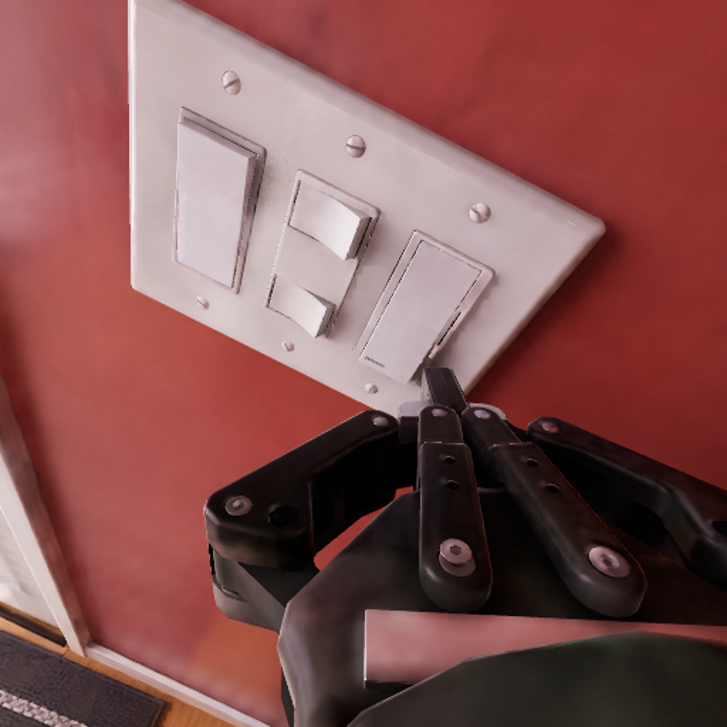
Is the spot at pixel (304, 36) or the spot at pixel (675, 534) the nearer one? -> The spot at pixel (675, 534).
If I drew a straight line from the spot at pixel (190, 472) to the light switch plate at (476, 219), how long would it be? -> 28.1cm.
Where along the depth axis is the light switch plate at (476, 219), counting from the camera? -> 14.1cm.
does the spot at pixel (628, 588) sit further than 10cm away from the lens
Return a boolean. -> False
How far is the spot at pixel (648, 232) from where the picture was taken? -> 13.6cm.
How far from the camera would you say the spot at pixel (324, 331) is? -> 18.9cm.
